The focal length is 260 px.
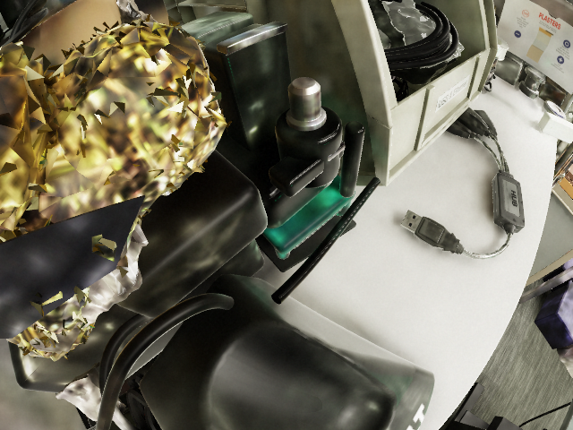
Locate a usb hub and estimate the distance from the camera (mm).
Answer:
[504, 183], 168 mm

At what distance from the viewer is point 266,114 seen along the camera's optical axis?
11.5cm

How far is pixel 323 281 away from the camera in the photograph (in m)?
0.160

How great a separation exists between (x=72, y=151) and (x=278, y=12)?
0.446ft

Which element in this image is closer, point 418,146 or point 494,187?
point 418,146

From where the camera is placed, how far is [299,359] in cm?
8.5

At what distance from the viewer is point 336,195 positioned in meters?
0.145

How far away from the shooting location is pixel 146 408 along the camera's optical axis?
0.076 metres

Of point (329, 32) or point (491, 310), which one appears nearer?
point (329, 32)

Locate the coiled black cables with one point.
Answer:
(400, 55)

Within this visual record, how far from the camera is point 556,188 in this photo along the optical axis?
0.752 meters

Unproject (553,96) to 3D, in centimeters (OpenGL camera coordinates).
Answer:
(43.4, 19.2, -23.0)

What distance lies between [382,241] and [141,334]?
15.3cm

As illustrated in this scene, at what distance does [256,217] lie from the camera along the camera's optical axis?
0.092 m

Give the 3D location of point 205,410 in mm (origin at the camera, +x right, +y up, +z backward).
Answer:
(-25, -61, -63)

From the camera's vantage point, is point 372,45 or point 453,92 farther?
point 453,92

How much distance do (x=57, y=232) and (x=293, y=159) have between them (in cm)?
7.9

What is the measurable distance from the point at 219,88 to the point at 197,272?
0.076 meters

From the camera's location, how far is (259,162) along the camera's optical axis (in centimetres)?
12.0
